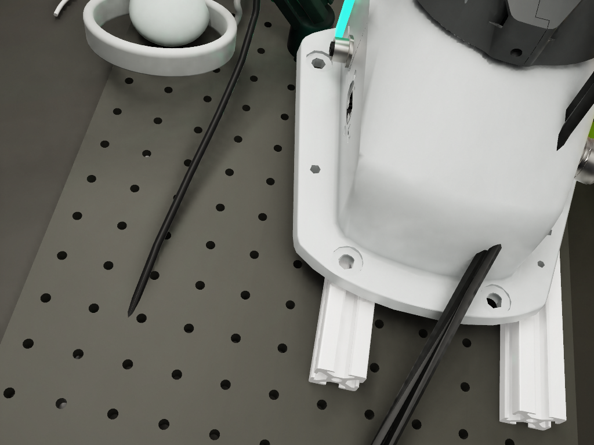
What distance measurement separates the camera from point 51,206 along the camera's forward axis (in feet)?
1.28

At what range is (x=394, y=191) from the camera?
1.023 ft

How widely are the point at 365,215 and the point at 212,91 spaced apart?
6.23 inches

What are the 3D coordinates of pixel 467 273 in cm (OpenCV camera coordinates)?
(8.3, 2.5, 32.8)

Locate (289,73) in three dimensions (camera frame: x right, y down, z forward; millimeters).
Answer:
(-5, -100, 450)

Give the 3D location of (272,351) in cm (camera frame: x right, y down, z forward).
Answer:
(-1.3, 6.9, 35.5)

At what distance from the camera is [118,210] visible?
1.249ft

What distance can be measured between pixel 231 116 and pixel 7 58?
0.499ft

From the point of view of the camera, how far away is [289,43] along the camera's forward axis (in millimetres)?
453

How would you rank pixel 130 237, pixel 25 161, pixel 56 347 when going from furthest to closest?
1. pixel 25 161
2. pixel 130 237
3. pixel 56 347

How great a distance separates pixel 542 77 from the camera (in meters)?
0.30

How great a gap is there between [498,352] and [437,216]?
0.358 ft

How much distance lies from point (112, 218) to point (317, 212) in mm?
118

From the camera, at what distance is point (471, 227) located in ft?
1.03

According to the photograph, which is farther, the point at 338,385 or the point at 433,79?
the point at 338,385

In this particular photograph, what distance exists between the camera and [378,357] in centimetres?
36.3

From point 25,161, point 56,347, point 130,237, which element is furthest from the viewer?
point 25,161

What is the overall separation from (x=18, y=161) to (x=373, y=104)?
0.22 metres

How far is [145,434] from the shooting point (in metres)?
0.33

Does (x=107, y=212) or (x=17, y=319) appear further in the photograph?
(x=107, y=212)

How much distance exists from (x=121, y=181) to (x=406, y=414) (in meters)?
0.21

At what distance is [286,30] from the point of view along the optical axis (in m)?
0.47

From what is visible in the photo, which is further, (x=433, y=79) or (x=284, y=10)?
(x=284, y=10)
